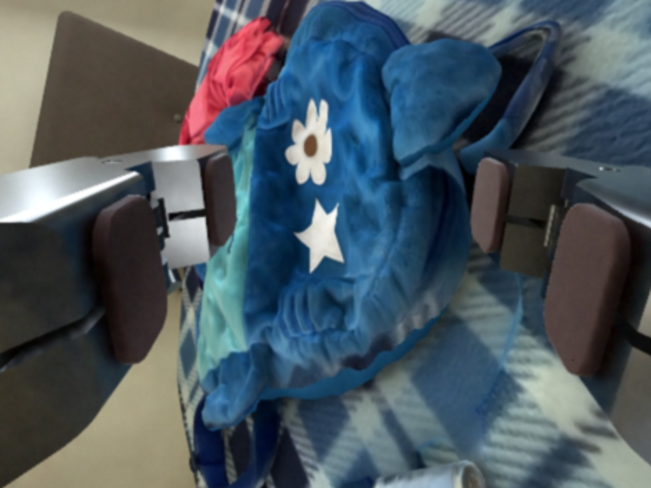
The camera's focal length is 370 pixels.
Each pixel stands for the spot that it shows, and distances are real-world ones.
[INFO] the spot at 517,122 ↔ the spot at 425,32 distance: 11 cm
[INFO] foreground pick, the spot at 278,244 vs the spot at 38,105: the spot at 278,244
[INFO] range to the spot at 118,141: 67 cm
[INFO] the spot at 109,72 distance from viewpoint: 68 cm
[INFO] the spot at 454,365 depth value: 20 cm
